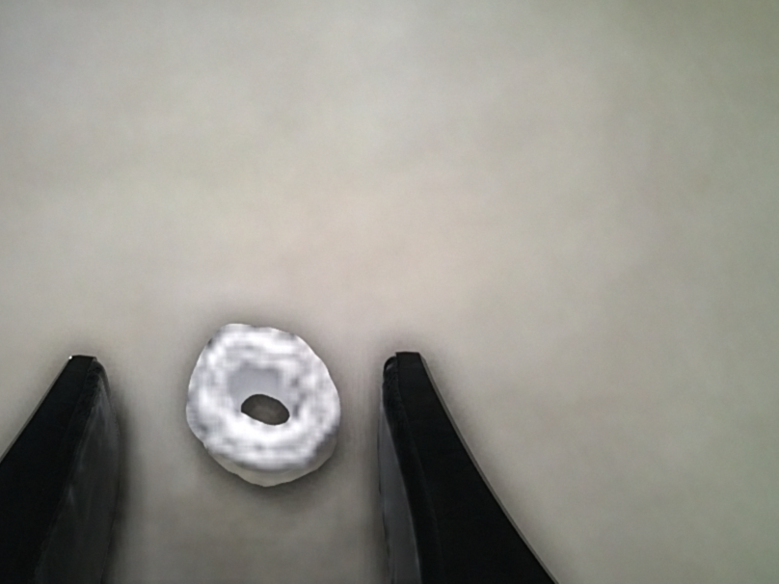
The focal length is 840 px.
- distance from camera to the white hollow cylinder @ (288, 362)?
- About 10.8 cm from the camera.
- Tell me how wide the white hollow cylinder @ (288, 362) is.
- It's about 2.0 cm across.
